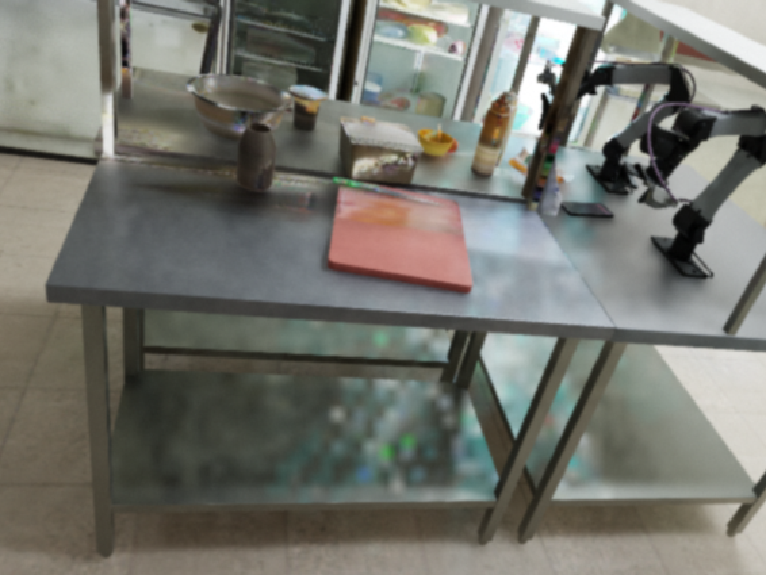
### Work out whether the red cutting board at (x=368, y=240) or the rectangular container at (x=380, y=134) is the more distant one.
Ranking the red cutting board at (x=368, y=240) and the rectangular container at (x=380, y=134) by depth, the farther comes out as the rectangular container.

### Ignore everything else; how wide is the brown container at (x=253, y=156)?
Side to side, the width of the brown container at (x=253, y=156) is about 0.09 m.

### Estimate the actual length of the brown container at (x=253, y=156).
In real life, the brown container at (x=253, y=156) is about 0.16 m long.

